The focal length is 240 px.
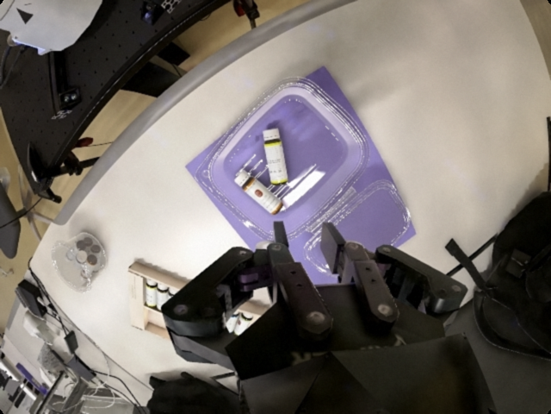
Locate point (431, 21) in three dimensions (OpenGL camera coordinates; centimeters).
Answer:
(26.8, 31.7, -25.1)

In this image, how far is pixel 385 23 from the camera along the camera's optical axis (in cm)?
26.2

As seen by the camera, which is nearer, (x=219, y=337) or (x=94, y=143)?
(x=219, y=337)

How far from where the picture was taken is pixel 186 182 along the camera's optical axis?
35.2 cm

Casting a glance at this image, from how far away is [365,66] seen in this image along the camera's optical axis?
29.0 centimetres

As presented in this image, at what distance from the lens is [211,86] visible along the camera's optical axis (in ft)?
0.996

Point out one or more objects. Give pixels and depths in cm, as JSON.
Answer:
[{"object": "black bag", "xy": [505, 285], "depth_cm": 32.1}, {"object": "small white bottle", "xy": [273, 159], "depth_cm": 31.1}]

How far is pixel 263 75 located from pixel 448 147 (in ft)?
1.093

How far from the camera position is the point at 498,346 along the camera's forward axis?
0.290 metres

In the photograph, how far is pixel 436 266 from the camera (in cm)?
40.6

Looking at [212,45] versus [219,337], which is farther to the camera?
[212,45]

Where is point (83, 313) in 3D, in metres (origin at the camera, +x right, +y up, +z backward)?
(-0.567, -0.313, -0.479)

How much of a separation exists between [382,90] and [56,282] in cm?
90.2

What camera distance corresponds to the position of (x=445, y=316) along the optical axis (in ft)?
0.257

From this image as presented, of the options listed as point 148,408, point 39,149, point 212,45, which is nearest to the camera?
point 39,149

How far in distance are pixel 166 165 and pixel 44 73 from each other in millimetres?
348

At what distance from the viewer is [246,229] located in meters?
0.375

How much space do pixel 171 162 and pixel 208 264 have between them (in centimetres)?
18.8
